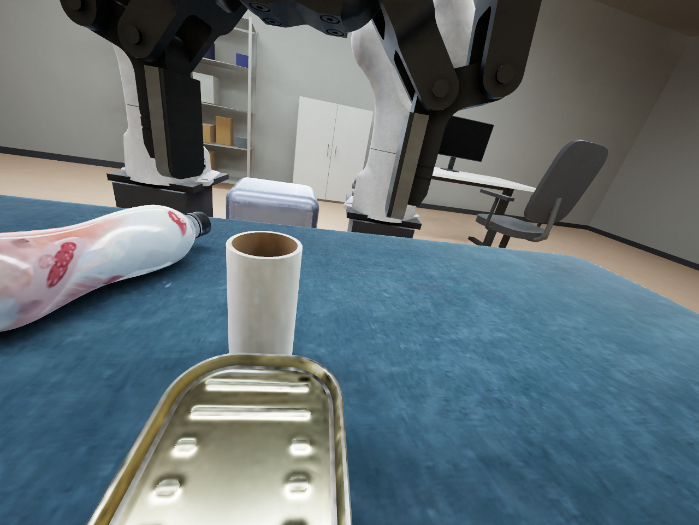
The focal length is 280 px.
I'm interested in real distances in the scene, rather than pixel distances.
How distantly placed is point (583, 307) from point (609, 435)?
0.821 ft

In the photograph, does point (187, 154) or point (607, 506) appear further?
point (607, 506)

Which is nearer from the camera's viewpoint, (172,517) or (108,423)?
(172,517)

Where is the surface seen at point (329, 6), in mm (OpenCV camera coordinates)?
(-6, -78, 85)

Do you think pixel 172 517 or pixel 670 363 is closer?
pixel 172 517

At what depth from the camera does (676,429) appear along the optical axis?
0.734 feet

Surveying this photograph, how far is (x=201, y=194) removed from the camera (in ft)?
2.174

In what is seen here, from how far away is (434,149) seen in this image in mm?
101

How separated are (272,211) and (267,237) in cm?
45.5

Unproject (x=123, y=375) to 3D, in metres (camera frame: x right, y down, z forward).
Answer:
(-0.149, 0.075, 0.184)

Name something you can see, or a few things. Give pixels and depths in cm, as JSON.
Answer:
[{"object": "cardboard tube", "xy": [267, 318], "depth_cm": 17.5}]

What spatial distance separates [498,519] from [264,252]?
206 mm

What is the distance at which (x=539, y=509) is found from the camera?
15.4 centimetres

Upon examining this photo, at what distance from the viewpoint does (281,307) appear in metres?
0.177

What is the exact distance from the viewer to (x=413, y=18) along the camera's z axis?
79 mm

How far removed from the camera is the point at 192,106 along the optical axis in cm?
11.3

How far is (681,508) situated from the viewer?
16.8 centimetres

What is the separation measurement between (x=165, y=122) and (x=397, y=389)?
21.2cm
